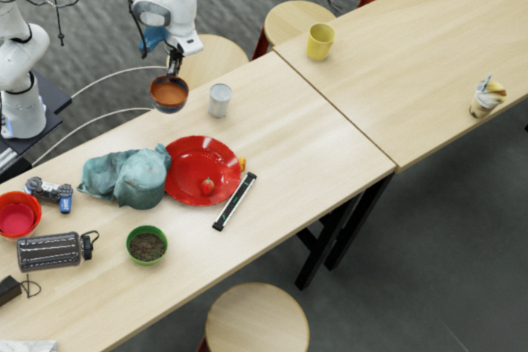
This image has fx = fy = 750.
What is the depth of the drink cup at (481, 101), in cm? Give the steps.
Physical size ≈ 14.4 cm
Edge pixels: (469, 114), (499, 84)
Size in pixels = √((499 - 469)² + (114 - 84)²) = 42 px
Distance = focal length · physical size / size in pixels = 750 · 14.4 / 42 = 257.1 cm
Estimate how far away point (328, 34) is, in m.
2.64
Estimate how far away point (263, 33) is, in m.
3.29
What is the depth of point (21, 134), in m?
2.52
